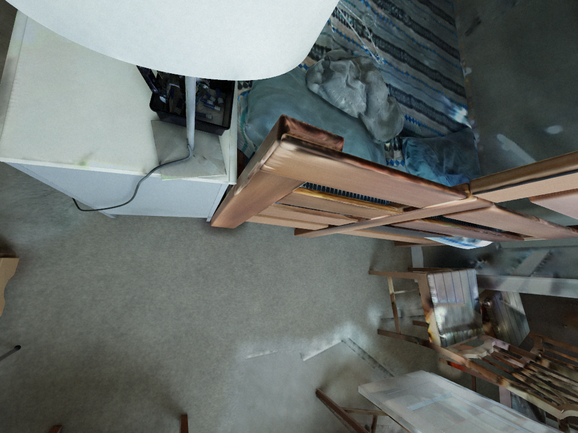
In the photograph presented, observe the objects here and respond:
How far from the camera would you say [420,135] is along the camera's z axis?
1.16m

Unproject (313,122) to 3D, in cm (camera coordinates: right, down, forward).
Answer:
(7.7, -29.6, 67.0)

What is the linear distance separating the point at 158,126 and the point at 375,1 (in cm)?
149.5

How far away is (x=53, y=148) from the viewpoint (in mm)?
434

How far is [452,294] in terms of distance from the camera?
1258 mm

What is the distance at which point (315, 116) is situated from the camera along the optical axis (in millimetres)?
688

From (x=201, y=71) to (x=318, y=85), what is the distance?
68.3 cm

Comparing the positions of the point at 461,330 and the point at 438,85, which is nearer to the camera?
the point at 461,330

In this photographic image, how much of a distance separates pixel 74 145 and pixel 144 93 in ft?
0.64

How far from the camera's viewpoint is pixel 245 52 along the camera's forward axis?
17.9 centimetres

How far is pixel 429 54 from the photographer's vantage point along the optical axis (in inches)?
54.38

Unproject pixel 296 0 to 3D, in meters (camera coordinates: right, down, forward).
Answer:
(0.005, -0.155, 0.154)

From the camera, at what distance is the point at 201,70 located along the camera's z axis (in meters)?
0.18

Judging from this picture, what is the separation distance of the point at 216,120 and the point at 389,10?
1435 mm

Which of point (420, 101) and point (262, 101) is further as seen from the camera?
point (420, 101)

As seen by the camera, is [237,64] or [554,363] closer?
[237,64]

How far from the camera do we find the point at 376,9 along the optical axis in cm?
122.3
